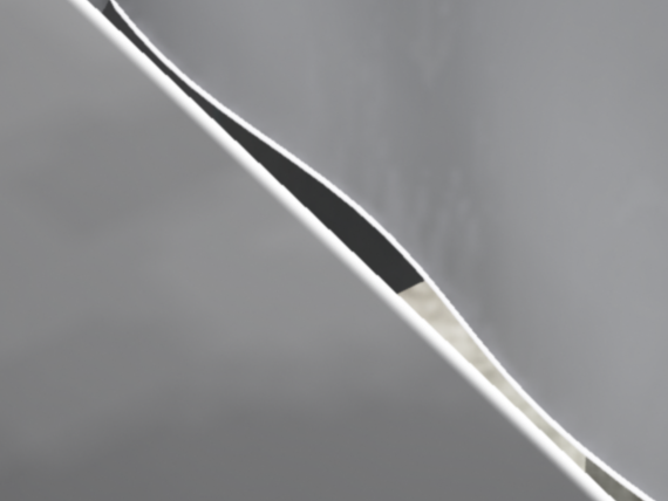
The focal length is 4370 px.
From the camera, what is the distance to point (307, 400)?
53.11 inches

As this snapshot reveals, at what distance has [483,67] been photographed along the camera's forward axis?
1.627 m

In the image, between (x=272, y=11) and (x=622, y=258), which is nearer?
(x=622, y=258)

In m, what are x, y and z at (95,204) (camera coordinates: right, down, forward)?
(-0.078, -0.015, 1.423)

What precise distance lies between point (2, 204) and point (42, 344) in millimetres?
71

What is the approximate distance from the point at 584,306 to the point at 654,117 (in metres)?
0.110

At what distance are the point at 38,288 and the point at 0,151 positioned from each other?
0.072 meters

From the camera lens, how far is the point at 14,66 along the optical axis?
1.480 metres

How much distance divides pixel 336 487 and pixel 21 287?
13.8 cm

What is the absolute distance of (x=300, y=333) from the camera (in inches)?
54.07

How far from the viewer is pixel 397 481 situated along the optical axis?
52.00 inches

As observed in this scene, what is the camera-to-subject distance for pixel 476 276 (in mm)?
1693

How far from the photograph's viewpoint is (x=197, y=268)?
1.398 m

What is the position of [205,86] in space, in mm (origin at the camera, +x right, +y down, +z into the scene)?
(-54, -69, 1829)

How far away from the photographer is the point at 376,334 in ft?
4.503

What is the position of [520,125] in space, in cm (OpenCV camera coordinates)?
(6.9, -4.6, 161.6)

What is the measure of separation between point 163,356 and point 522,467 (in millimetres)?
122

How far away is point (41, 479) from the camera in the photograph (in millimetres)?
1323

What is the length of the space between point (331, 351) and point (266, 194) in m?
0.080
